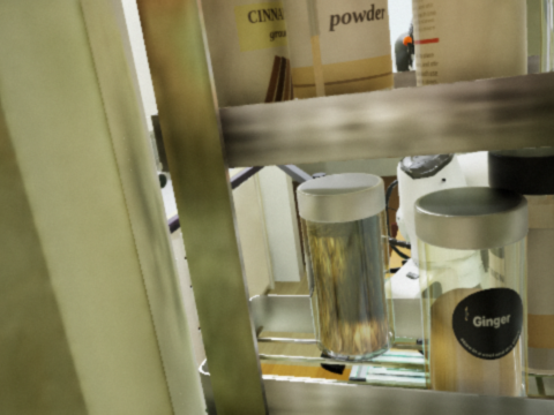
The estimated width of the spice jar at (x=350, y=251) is 4 centimeters.
